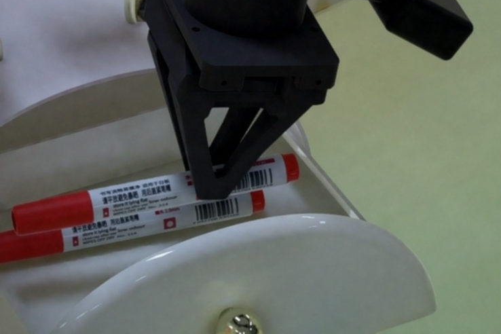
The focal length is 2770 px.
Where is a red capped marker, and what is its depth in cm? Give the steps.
Pixel: (180, 189)
Endpoints: (143, 179), (149, 211)
Size in pixels = sqrt((149 - 143)**2 + (211 - 179)**2) = 33 px
Physical size ~ 1.5 cm
Distance = focal length * physical size / size in pixels = 2770 * 1.5 / 33 = 125.9 cm
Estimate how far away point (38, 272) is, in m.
1.334
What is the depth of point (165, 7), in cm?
128.0
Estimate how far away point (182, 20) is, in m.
1.254
